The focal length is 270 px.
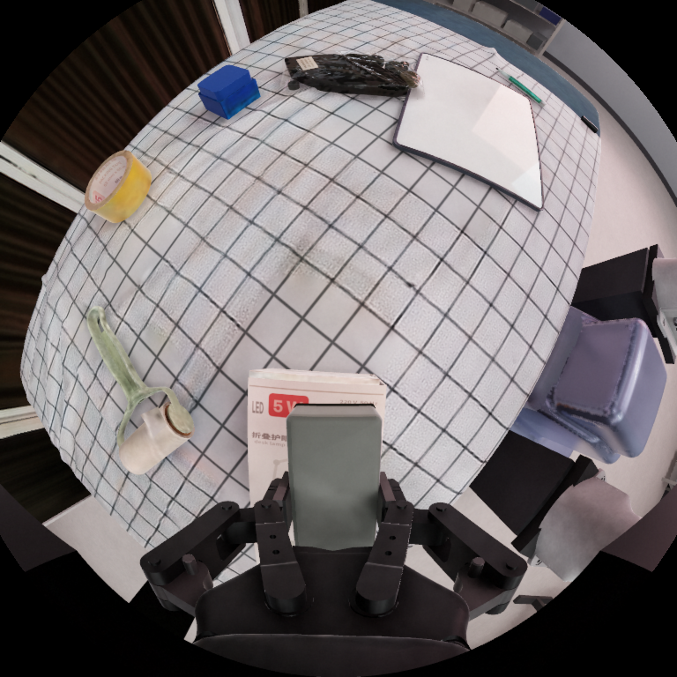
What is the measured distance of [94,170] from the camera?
42.2 centimetres

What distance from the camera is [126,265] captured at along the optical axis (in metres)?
0.264

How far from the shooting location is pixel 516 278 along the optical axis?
26.8cm

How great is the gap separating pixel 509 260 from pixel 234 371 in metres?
0.336

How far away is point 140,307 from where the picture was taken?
0.862 feet

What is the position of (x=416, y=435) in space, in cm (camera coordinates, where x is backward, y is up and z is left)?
(-26.3, -10.1, -8.2)

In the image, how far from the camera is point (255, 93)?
0.846ft

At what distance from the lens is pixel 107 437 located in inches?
10.13

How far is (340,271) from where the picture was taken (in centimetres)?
26.6

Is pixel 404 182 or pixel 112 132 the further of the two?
pixel 112 132

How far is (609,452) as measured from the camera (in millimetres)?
311

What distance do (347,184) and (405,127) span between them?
12.4cm

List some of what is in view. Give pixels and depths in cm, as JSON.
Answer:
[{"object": "yellow tape roll", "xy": [123, 192], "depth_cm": 22.5}, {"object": "whiteboard eraser", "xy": [326, 478], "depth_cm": 12.7}, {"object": "blue block", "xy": [223, 85], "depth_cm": 21.6}, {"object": "lint roller", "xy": [174, 418], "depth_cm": 22.4}]

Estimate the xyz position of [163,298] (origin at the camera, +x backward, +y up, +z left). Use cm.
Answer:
(-26.3, 4.6, 20.1)

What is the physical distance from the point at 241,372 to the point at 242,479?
12.2 cm

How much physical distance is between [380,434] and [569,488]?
1.205 feet

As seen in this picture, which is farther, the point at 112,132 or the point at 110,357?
the point at 112,132

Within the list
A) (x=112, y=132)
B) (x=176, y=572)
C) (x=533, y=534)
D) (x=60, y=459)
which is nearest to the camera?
(x=176, y=572)
